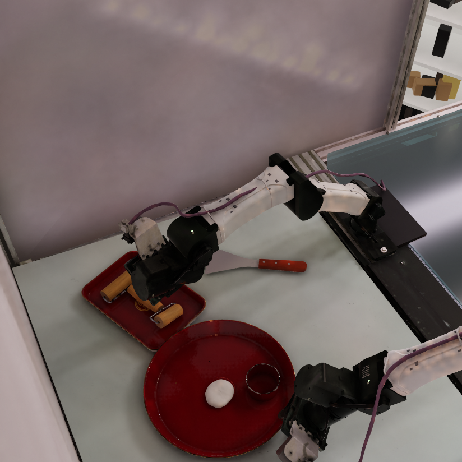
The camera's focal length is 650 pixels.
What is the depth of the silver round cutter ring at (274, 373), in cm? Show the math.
Actual size: about 7.5 cm
Opposite edges: (263, 363), (263, 401)
Apparent size = 401 - 363 = 38 px
Depth = focal length * actual size / apparent size = 650 * 7.5 / 38 = 128.3 cm
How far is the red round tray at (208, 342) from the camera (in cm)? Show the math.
Actual size: about 29.4 cm
Opposite edges: (193, 454), (242, 321)
Apparent size = sqrt((242 - 193)^2 + (454 - 321)^2) = 142 px
Depth = focal length * actual size / apparent size = 650 * 29.4 / 142 = 134.6 cm
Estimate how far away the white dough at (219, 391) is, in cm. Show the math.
Actual size: about 6.0 cm
Opposite edges: (212, 406), (225, 380)
Apparent size = sqrt((225 - 212)^2 + (406 - 380)^2) = 29 px
Depth = focal length * actual size / apparent size = 650 * 6.0 / 29 = 134.5 cm
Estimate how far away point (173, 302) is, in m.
1.437
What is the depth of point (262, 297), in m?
1.463
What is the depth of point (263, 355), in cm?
136.4
